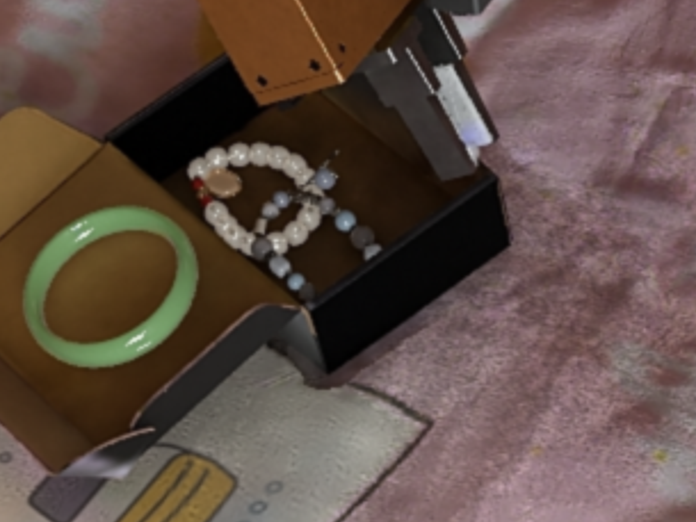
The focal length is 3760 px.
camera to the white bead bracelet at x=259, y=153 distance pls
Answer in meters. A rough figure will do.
About 1.7 m from the camera.
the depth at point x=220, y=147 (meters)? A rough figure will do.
About 1.7 m from the camera.
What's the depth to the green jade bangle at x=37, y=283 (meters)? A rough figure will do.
The depth is 1.6 m.
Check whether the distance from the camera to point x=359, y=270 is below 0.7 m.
no
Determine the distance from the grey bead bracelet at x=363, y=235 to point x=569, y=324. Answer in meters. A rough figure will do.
Around 0.1 m.
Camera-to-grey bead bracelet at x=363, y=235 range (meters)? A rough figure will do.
Somewhere near 1.6 m.
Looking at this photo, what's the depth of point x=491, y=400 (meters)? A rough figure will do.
Estimated at 1.5 m.
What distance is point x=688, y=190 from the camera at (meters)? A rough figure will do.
Point x=688, y=190 sits about 1.6 m away.
